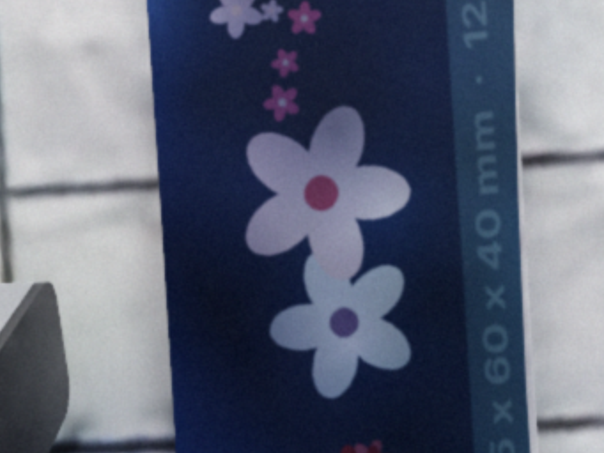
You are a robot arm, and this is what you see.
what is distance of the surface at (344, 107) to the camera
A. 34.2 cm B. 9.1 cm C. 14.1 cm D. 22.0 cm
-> C
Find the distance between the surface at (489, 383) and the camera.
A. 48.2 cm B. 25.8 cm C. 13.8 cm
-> C
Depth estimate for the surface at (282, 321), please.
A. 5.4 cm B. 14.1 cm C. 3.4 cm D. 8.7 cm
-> B
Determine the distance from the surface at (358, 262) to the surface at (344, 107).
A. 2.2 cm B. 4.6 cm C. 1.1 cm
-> A
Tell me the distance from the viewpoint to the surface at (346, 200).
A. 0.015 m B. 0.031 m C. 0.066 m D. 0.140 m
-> D
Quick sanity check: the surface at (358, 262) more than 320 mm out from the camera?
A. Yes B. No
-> B
